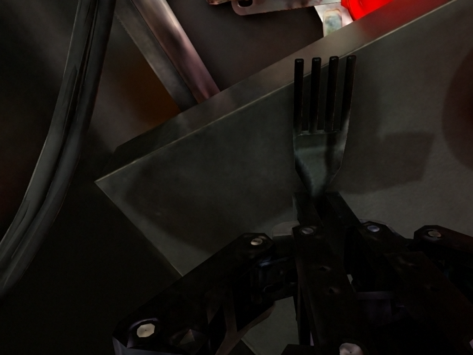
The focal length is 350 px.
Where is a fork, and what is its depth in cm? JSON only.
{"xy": [320, 160], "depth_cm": 15.2}
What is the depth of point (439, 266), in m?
0.11
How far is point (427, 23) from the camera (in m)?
0.14
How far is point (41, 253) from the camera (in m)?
0.14
